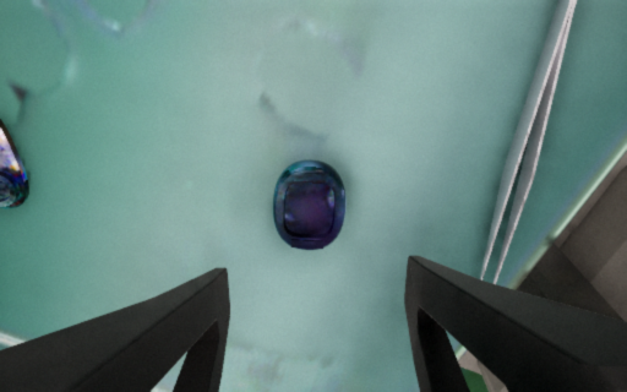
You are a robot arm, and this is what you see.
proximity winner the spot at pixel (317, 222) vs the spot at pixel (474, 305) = The spot at pixel (474, 305)
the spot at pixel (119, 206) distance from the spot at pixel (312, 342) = 90 millimetres
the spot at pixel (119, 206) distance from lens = 168 millimetres
